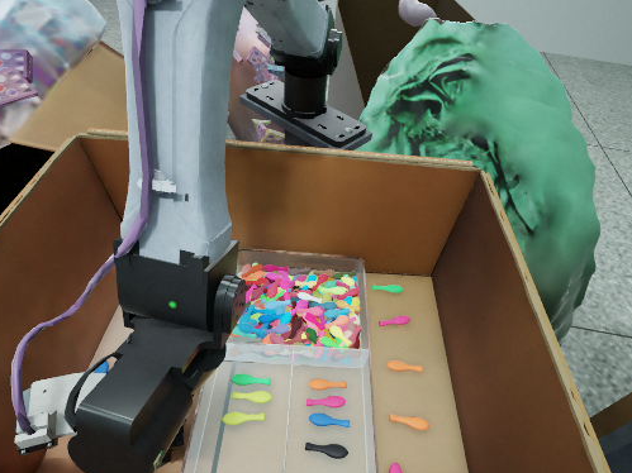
The depth at the clear plastic tray at pixel (208,469) is 401 mm.
The depth at pixel (177,125) is 227 mm.
Pixel (196,23) and pixel (31,168) differ in depth, and the closer of them is pixel (196,23).
The range from the camera to pixel (535,388) is 316 mm.
The real-world distance between pixel (196,23) and the clear plastic tray at pixel (208,469) is approximately 409 mm.
